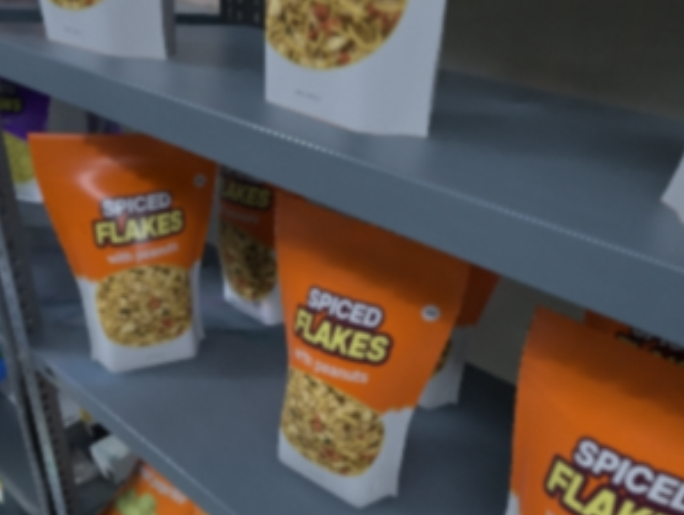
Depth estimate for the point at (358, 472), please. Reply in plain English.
The distance between the lens and the point at (358, 472) is 515 millimetres.
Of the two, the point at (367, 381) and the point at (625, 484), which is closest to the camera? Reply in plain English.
In the comparison between the point at (367, 381) and the point at (625, 484), the closer to the camera is the point at (625, 484).
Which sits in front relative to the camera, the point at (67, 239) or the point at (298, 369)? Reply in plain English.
Looking at the point at (67, 239) and the point at (298, 369), what sits nearer the lens is the point at (298, 369).
